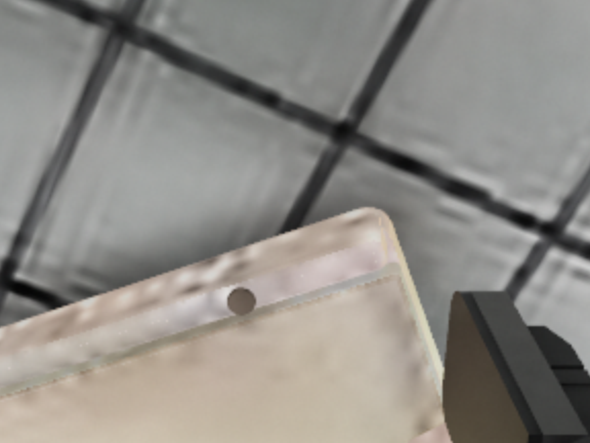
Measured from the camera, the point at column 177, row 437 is 7 inches away.
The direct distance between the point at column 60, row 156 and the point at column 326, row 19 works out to 2 inches.
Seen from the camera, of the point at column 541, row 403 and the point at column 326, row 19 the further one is the point at column 326, row 19.
